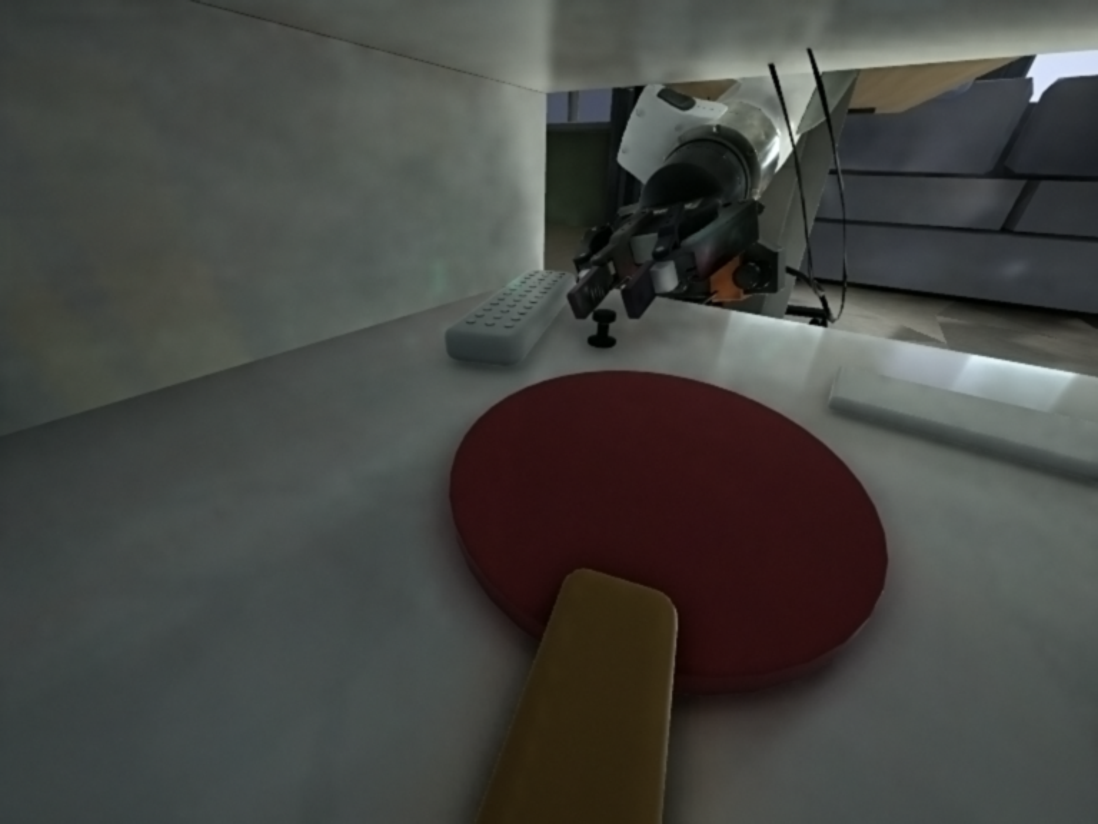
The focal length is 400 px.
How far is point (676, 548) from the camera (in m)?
0.117
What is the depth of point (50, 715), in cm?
8.7
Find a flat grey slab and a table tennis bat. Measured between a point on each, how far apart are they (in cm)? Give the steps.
Flat grey slab: pixel (964, 424), depth ≈ 18.4 cm
Table tennis bat: pixel (714, 508), depth ≈ 13.1 cm
Offset across the image ≈ 13.8 cm
Depth offset = 18.4 - 13.1 = 5.3 cm
Straight-line distance = √(offset across the image² + depth offset²) = √(13.8² + 5.3²) = 14.8 cm
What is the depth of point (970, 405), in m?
0.200
